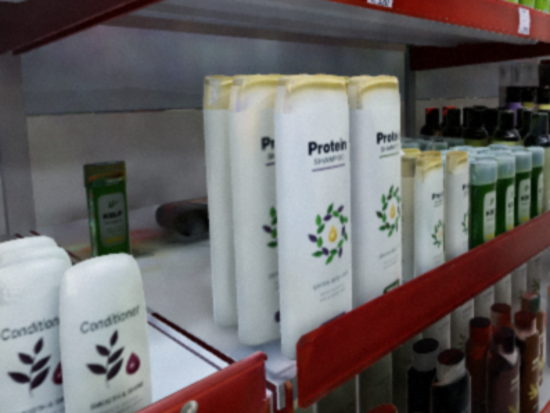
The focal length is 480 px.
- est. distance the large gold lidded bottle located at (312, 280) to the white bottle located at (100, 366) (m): 0.14
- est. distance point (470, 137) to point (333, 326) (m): 0.49
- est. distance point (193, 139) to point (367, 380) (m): 0.52
